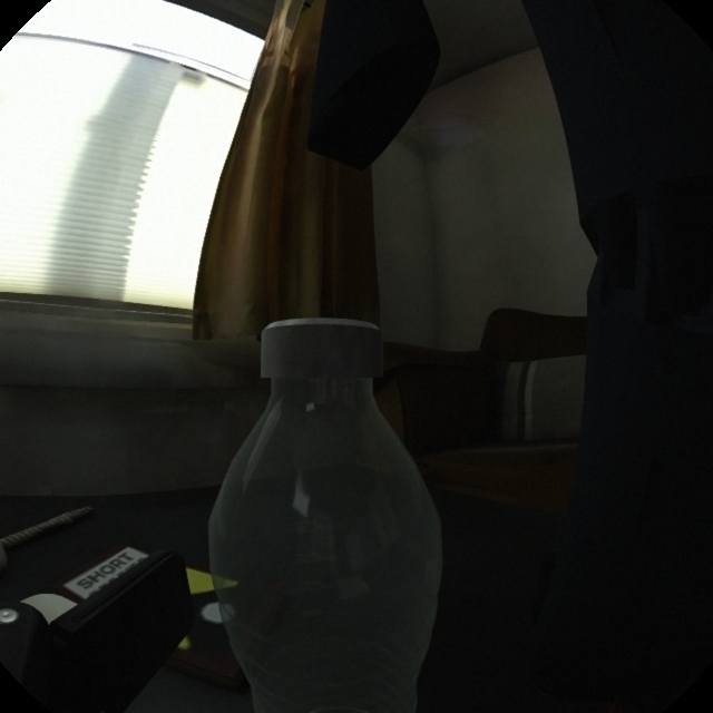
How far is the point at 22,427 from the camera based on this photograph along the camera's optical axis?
1.534 feet

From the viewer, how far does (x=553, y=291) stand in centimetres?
131.9

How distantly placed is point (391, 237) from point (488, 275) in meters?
0.548

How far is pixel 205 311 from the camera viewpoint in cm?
71.7

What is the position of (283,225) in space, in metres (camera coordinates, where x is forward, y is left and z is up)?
(0.803, 0.195, 0.350)

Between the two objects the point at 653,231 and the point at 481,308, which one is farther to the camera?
the point at 481,308

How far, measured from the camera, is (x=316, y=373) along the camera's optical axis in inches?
2.54

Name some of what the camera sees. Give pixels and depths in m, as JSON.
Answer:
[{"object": "cord", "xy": [58, 523], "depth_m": 0.223}]

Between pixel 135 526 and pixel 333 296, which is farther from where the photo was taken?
pixel 333 296

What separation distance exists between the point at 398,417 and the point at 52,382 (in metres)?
0.806

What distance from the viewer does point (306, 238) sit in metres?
0.741

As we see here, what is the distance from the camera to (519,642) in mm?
138

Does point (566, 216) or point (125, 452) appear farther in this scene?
point (566, 216)

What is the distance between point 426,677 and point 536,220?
5.749 feet

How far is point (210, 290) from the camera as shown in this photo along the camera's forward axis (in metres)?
0.723

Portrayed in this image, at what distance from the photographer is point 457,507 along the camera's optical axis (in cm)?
39.9

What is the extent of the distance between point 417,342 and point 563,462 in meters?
1.169

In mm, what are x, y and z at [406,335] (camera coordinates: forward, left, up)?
(1556, -241, 100)
